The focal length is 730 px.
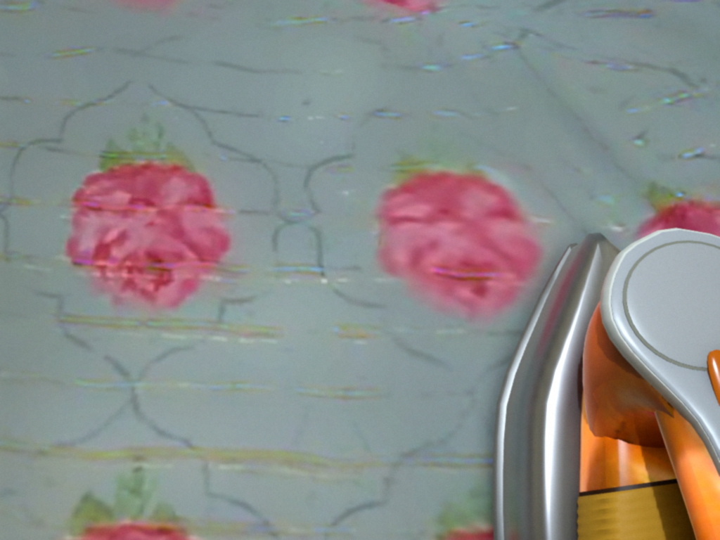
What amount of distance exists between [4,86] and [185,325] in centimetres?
16.3

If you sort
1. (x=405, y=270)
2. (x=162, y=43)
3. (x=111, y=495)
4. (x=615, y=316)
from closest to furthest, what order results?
(x=615, y=316) < (x=111, y=495) < (x=405, y=270) < (x=162, y=43)

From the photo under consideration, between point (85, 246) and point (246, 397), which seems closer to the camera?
point (246, 397)

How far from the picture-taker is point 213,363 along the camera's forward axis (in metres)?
0.324

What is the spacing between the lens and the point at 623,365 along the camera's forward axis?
22.7 centimetres

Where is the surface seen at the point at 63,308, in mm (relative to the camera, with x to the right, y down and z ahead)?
(-135, 17, 332)

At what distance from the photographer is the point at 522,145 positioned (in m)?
0.360

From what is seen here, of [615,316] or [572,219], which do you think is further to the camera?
[572,219]

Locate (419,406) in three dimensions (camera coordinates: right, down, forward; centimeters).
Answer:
(2.6, 5.9, 31.8)

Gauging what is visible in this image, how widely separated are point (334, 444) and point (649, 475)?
127mm

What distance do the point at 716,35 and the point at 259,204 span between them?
236mm

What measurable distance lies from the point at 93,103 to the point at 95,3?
0.062 metres

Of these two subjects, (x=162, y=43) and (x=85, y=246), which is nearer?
(x=85, y=246)

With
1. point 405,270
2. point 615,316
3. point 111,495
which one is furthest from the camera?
point 405,270

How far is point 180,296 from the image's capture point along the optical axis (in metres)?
0.334

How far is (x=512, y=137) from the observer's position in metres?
0.362

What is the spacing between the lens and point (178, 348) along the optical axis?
326 mm

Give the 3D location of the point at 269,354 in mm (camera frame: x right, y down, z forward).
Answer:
(-40, 37, 326)

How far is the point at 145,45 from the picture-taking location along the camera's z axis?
381mm

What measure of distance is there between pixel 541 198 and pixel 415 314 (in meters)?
0.086

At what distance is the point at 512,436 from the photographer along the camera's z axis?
0.286 m

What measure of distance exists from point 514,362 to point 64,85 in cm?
26.2

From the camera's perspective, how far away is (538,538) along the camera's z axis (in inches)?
10.18
